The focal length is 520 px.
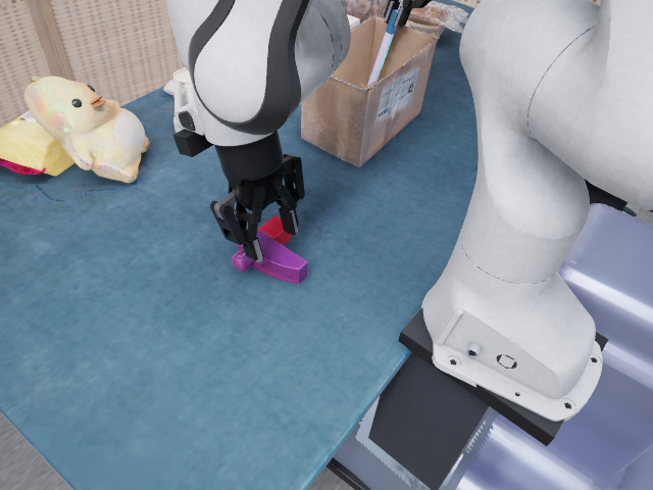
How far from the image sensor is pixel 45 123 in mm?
755

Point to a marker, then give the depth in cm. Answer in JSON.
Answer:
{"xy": [380, 56], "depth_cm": 96.4}

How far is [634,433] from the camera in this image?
78.0 centimetres

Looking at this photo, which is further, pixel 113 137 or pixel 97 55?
pixel 97 55

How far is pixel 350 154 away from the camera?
0.896m

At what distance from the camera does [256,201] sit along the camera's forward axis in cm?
62.5

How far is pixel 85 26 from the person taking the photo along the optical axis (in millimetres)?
1481

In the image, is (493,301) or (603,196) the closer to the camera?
(493,301)

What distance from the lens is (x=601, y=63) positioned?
358 mm

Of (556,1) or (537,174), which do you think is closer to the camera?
(556,1)

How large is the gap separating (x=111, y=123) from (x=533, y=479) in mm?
909

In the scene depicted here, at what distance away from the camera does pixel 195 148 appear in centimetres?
62.1

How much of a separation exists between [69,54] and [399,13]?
1.051m

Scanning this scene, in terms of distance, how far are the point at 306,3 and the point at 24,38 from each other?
52.06 inches

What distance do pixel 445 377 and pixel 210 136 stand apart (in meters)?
0.410

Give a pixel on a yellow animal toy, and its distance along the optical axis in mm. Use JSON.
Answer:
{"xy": [93, 140], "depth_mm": 778}

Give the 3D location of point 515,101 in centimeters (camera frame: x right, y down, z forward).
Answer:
(15.7, -11.9, 43.5)

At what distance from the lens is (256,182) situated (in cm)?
62.6

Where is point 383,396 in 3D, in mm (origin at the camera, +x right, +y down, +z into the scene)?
(87, 232, 801)
